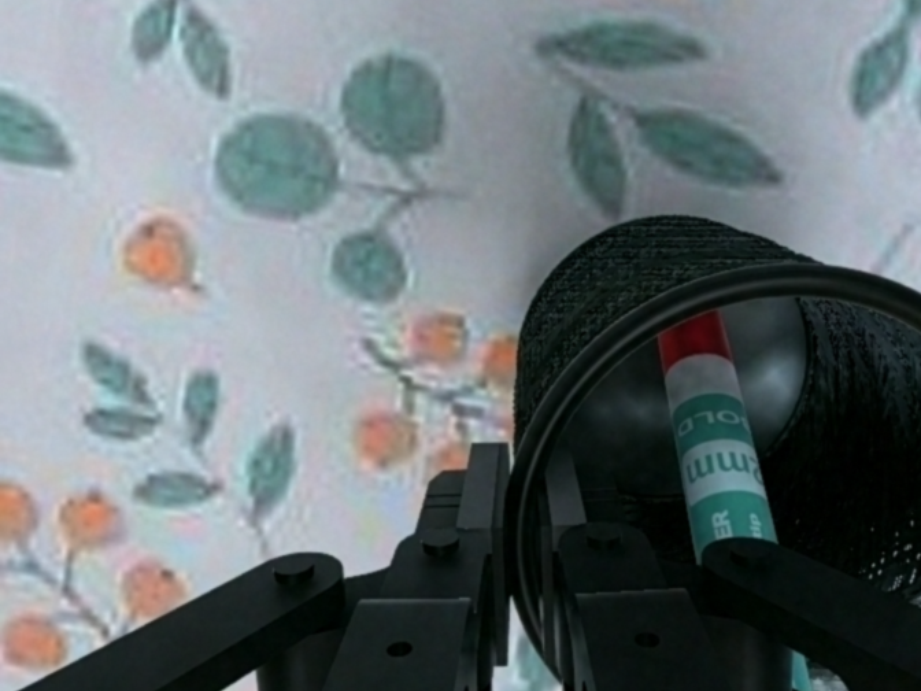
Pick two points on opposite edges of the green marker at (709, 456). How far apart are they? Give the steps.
Real span ≈ 1.6 cm
Endpoints: (680, 463), (753, 446)
Span in the image = √((753 - 680)² + (463 - 446)²) = 75 px
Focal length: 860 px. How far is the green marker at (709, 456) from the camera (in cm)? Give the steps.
Depth = focal length · real span / span in the image = 860 · 1.6 / 75 = 18.3 cm
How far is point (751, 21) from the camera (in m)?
0.25
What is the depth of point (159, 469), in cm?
27.3
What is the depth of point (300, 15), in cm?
25.0
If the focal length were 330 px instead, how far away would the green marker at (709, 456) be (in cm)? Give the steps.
Depth = focal length · real span / span in the image = 330 · 1.6 / 75 = 7.0 cm
